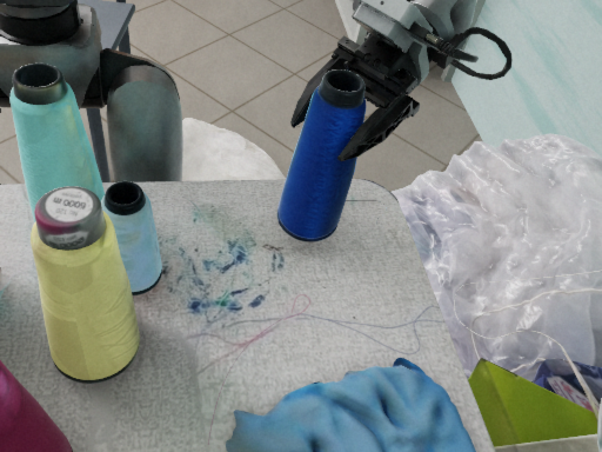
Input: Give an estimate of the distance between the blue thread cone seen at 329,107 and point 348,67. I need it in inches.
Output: Roughly 2.7 inches
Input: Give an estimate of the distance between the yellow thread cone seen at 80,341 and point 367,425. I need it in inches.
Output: Roughly 9.1 inches
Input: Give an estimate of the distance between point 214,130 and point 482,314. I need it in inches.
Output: Roughly 34.2 inches
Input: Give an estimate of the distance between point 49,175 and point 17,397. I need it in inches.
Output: Roughly 8.3 inches
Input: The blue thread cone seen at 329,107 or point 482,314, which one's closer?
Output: The blue thread cone seen at 329,107
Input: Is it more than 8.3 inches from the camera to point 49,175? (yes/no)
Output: Yes
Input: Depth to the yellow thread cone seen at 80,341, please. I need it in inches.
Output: Roughly 15.2 inches
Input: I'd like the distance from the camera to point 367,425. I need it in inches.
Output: Roughly 17.3 inches
